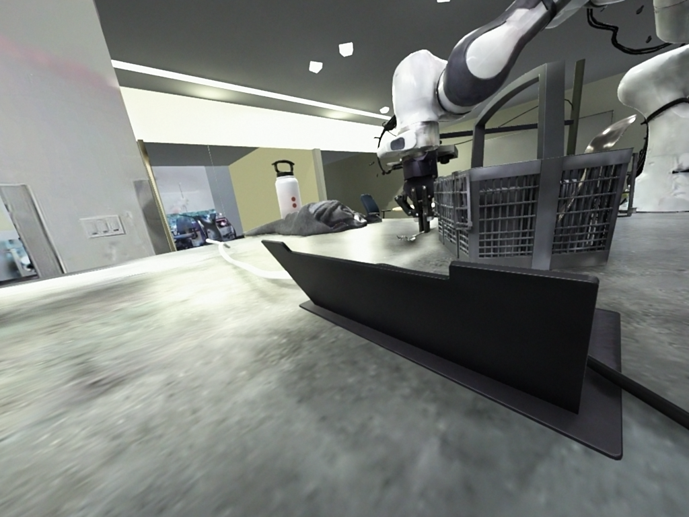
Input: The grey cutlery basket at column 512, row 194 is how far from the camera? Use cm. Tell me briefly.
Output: Roughly 30.0 cm.
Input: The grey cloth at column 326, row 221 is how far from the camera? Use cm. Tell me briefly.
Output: Roughly 80.9 cm.
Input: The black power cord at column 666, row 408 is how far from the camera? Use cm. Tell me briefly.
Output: Roughly 9.4 cm.
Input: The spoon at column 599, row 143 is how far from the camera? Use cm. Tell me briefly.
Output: Roughly 25.8 cm.
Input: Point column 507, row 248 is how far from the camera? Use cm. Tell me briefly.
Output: Roughly 31.7 cm.
